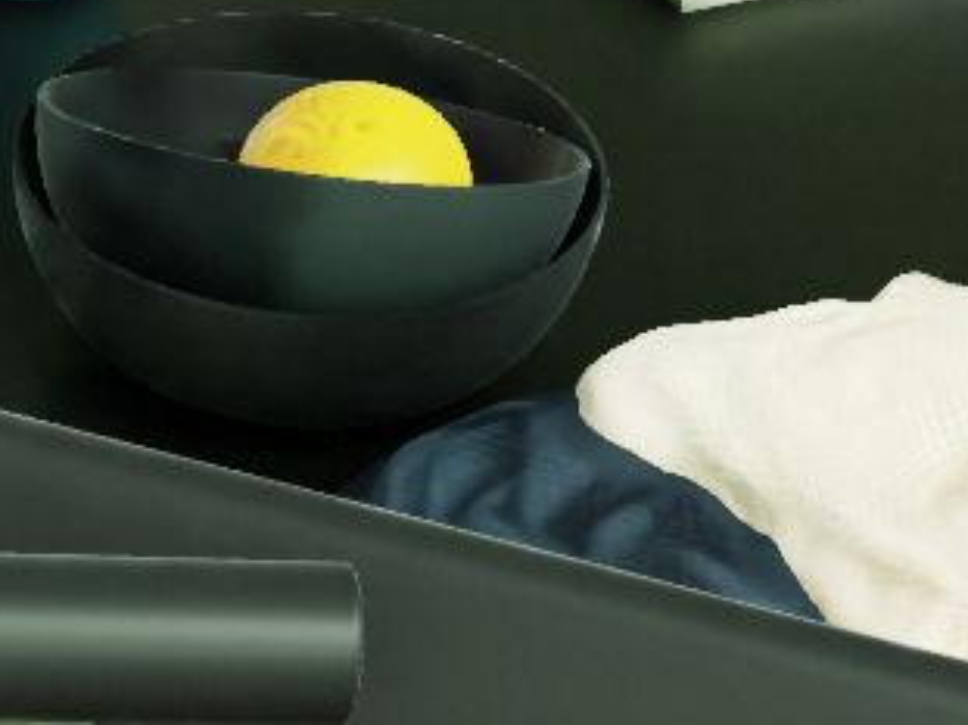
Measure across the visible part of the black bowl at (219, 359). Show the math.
True span ≈ 17.0 cm
Edges: (22, 220), (600, 220)
Apparent span = 600 - 22 = 578 px
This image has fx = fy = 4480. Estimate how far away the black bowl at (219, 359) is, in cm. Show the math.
Distance from the camera = focal length × true span / apparent span = 4480 × 17.0 / 578 = 131.8 cm
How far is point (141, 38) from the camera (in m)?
1.331
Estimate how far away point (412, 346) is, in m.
1.213
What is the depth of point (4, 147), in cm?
138.3
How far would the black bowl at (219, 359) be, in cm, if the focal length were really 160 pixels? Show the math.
Distance from the camera = focal length × true span / apparent span = 160 × 17.0 / 578 = 4.7 cm
